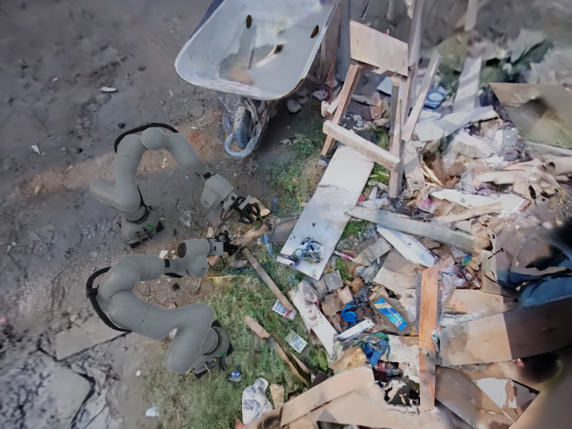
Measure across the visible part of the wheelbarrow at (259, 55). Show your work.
Physical size ≈ 66.8 cm
Edges: (208, 6), (295, 90)
Apparent size = sqrt((295 - 208)^2 + (90 - 6)^2) = 121 px
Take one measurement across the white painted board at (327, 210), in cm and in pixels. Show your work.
Physical size ≈ 23.6 cm
Edges: (308, 200), (346, 220)
Apparent size = sqrt((346 - 308)^2 + (220 - 200)^2) = 43 px
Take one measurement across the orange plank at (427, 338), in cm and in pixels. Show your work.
Physical size ≈ 50.2 cm
Edges: (425, 411), (429, 267)
Apparent size = sqrt((429 - 425)^2 + (411 - 267)^2) = 144 px
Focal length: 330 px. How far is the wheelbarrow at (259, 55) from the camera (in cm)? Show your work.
Distance = focal length * physical size / apparent size = 330 * 66.8 / 121 = 182.2 cm
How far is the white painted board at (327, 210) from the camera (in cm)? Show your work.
Distance = focal length * physical size / apparent size = 330 * 23.6 / 43 = 181.1 cm
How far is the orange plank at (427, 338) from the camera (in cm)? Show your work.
Distance = focal length * physical size / apparent size = 330 * 50.2 / 144 = 115.0 cm
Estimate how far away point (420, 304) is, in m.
1.216
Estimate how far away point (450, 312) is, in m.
1.207
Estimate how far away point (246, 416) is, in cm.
138.2
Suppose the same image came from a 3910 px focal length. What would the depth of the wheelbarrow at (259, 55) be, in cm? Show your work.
Distance = focal length * physical size / apparent size = 3910 * 66.8 / 121 = 2158.6 cm
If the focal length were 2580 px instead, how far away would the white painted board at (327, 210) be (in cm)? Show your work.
Distance = focal length * physical size / apparent size = 2580 * 23.6 / 43 = 1416.0 cm
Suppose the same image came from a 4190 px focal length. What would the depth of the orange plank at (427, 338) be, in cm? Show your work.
Distance = focal length * physical size / apparent size = 4190 * 50.2 / 144 = 1460.7 cm
